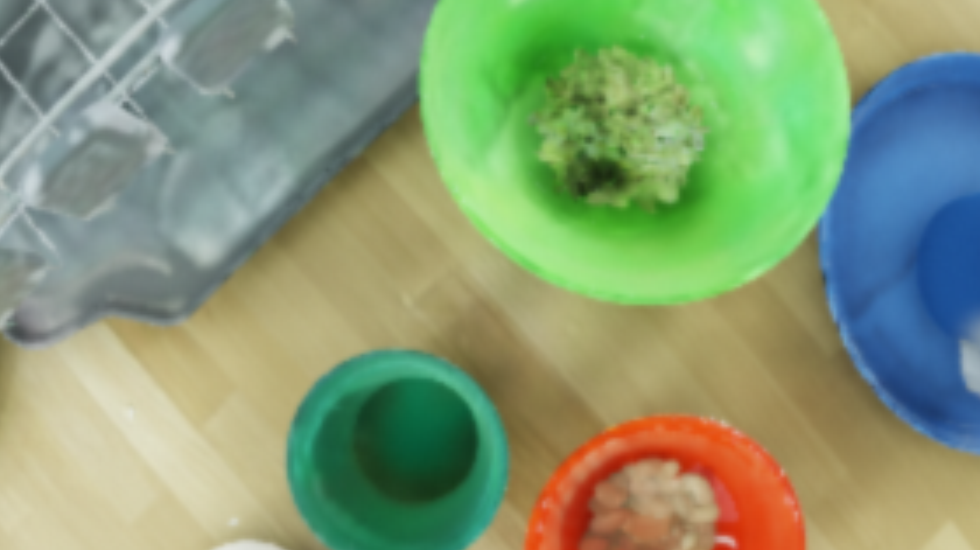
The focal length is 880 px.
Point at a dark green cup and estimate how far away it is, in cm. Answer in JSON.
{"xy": [404, 485], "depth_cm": 37.2}
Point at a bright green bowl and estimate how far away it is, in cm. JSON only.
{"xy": [649, 1], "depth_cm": 34.1}
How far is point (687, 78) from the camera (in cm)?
36.0
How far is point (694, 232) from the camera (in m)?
0.35
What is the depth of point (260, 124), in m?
0.34
